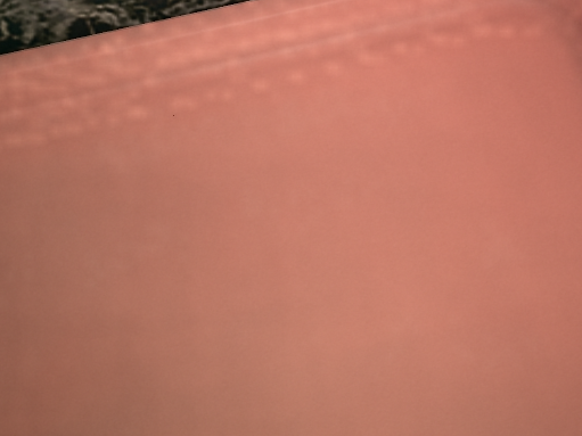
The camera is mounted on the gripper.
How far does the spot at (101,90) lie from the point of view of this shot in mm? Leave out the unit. 196
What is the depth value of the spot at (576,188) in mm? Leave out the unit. 200
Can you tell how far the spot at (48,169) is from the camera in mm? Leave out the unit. 191
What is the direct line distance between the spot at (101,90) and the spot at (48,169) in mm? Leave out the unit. 26
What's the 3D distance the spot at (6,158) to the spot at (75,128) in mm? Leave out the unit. 20
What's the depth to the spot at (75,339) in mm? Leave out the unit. 178
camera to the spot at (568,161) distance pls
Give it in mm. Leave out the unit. 202
